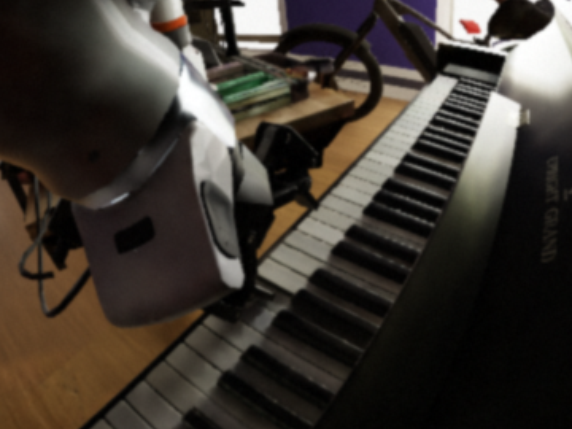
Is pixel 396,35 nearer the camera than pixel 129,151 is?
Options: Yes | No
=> No
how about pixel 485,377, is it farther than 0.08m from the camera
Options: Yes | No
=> Yes
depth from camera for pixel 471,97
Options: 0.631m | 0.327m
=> 0.631m
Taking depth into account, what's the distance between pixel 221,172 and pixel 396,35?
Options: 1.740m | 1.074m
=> 1.740m
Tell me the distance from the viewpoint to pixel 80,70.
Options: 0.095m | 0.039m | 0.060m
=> 0.095m
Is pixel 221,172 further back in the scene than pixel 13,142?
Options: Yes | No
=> Yes
